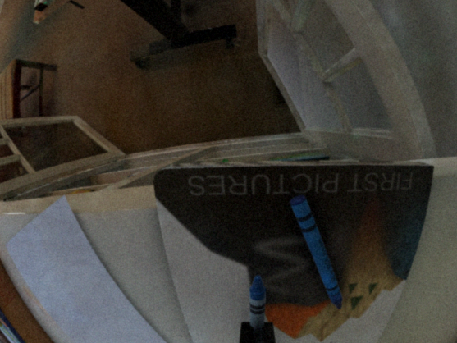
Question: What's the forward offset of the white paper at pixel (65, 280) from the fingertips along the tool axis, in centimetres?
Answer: 4 cm

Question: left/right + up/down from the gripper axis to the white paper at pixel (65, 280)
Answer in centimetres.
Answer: 20 cm left, 1 cm down

